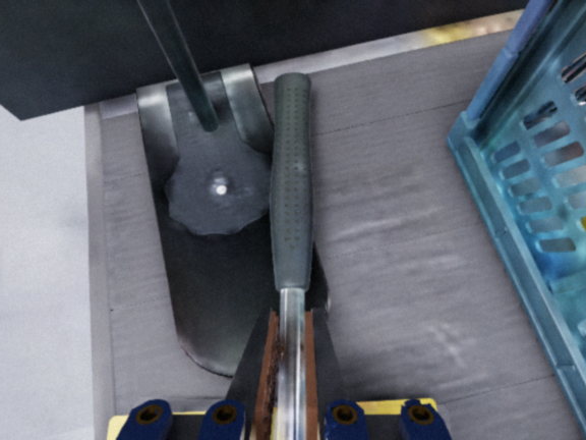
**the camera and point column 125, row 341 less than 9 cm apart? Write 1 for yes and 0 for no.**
0

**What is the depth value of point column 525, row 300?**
16.3 cm

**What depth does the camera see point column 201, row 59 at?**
21.9 cm

